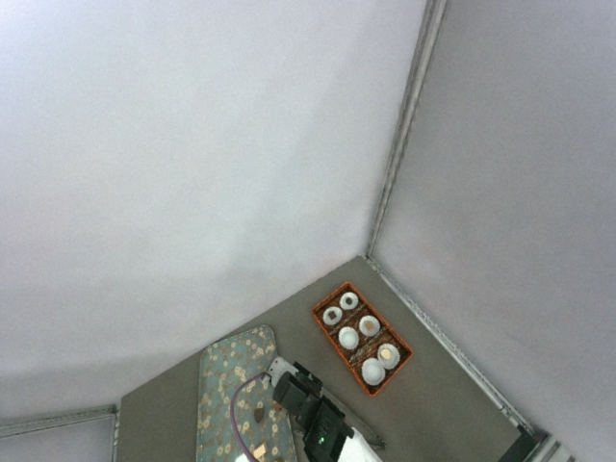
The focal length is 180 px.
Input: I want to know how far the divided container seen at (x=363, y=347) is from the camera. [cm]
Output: 65.2
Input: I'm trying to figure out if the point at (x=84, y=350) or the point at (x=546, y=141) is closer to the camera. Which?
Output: point at (x=546, y=141)
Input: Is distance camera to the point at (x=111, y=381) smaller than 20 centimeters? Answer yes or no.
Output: no
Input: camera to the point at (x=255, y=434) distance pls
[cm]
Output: 58.0
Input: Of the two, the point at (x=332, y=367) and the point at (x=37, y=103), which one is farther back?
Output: point at (x=332, y=367)
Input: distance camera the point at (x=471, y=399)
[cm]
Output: 57.6
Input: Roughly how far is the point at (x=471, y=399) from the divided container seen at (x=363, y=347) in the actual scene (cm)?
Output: 34.3
